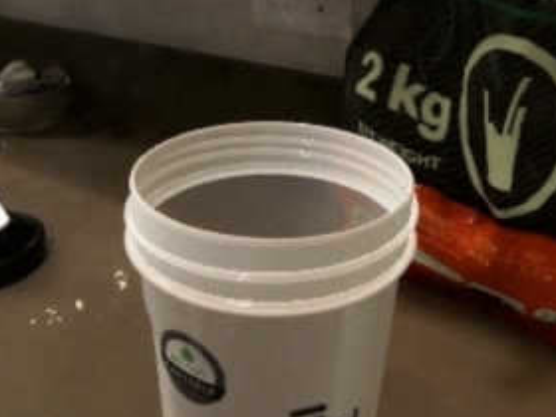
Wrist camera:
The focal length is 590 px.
(1) Which sits in front relative to the camera, the bigger cup at (275, 372) or the small dish at (46, 104)?
[a] the bigger cup
[b] the small dish
Solution: a
(2) Less than 20 centimetres between the lens and the surface at (82, 364)?
[a] Yes
[b] No
Solution: b
(3) Checking: how far is the surface at (50, 223) from my camera right now?
[a] 123 centimetres
[b] 81 centimetres
[c] 53 centimetres
[d] 187 centimetres
Solution: c
(4) Roughly how far is the bigger cup at (275, 372) from the surface at (80, 398) in the actual scene?
[a] 23 centimetres
[b] 33 centimetres
Solution: a
(5) Next: the surface at (249, 56) or the surface at (124, 374), which is closer to the camera?
[a] the surface at (124, 374)
[b] the surface at (249, 56)
Solution: a
(6) how far apart the small dish at (46, 104) and the surface at (82, 364)
[a] 77 centimetres
[b] 42 centimetres
[c] 141 centimetres
[d] 23 centimetres
Solution: b
(7) Estimate, in the real 3D scene, the distance from the surface at (124, 374) to the surface at (509, 223).
[a] 14 centimetres
[b] 25 centimetres
Solution: b
